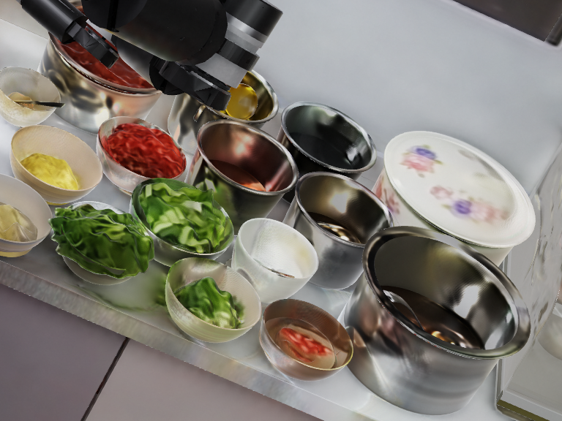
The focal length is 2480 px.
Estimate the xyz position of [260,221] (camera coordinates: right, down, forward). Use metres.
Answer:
(-0.030, 0.017, 3.737)

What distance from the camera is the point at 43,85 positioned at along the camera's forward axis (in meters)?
3.829

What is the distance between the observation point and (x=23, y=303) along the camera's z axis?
3.617 metres

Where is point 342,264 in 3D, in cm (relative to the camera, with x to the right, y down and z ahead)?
(9.4, 8.2, 378.1)

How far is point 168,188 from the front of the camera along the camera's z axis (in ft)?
12.199

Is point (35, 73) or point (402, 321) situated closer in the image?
point (402, 321)

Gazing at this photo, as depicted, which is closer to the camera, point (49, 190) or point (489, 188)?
point (49, 190)

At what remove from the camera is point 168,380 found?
3672mm

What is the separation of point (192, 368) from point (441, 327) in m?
0.406

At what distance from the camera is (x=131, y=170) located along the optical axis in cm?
375.4

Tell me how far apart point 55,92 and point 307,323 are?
21.16 inches

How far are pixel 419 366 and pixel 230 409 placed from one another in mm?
295

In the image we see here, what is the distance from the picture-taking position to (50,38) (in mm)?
3810

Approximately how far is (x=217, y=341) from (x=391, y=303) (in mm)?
258

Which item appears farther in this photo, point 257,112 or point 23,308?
point 257,112

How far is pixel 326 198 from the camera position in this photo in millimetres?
3890

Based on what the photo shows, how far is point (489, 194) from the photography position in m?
3.912

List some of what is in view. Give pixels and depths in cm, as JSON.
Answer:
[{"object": "floral lid", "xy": [429, 169], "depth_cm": 389.7}]
